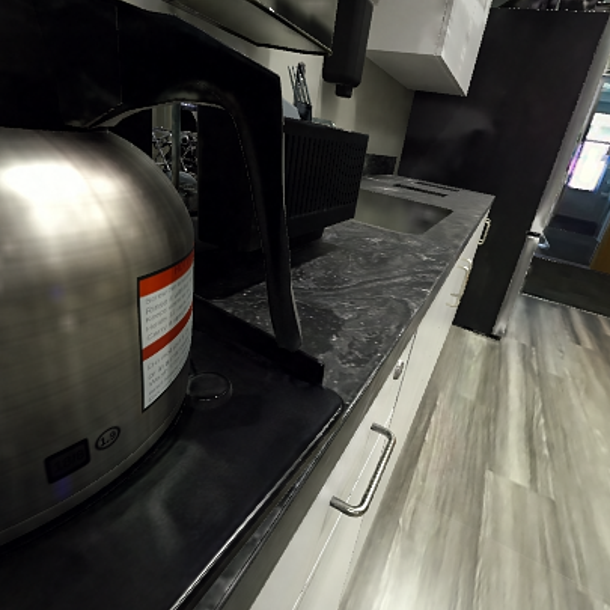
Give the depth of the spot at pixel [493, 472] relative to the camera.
122.9 cm
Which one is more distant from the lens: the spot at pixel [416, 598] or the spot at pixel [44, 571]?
The spot at pixel [416, 598]
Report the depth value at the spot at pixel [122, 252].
11.5 cm
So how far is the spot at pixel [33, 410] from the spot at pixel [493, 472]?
145.0 cm
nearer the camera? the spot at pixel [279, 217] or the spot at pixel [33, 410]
The spot at pixel [33, 410]
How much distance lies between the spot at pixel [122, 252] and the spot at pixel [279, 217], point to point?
5.6 cm
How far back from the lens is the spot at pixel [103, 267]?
10.9 cm
